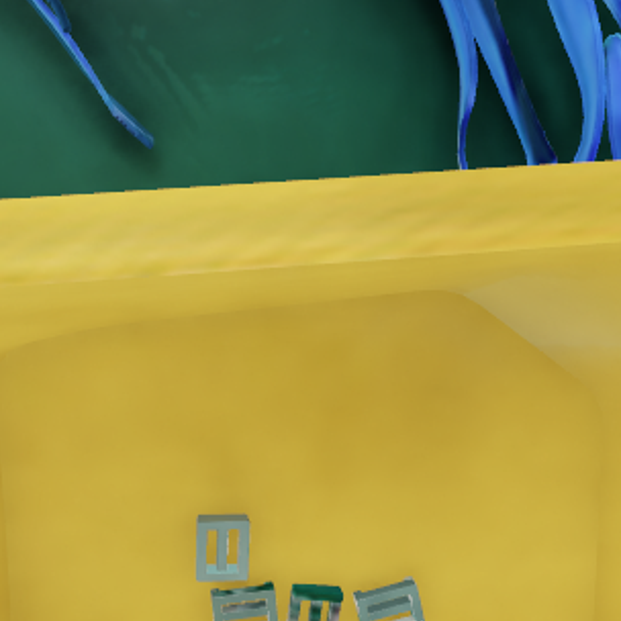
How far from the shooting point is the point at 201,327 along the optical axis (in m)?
0.203

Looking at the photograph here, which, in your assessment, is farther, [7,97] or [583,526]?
[583,526]

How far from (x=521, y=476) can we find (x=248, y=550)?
8.9 cm

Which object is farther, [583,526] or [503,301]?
[583,526]

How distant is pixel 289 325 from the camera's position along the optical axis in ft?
0.682

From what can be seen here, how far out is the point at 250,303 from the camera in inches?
7.55

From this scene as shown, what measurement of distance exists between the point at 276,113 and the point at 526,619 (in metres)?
0.182

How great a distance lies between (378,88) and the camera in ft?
0.703

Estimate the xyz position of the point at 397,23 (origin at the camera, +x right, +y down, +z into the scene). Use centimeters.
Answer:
(2.4, -8.5, 21.1)

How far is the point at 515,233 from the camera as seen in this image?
0.098 meters

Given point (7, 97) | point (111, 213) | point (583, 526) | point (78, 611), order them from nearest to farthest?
point (111, 213)
point (7, 97)
point (78, 611)
point (583, 526)

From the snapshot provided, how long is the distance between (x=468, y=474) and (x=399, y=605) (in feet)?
0.153

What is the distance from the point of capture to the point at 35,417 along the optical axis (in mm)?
198

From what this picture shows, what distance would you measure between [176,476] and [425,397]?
0.079 m

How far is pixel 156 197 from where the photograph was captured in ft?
0.279

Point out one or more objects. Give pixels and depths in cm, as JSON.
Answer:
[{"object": "plastic clip", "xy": [229, 572], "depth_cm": 21.4}]

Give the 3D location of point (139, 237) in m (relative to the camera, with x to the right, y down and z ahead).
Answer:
(-0.021, -0.009, 0.086)

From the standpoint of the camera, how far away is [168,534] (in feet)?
0.700
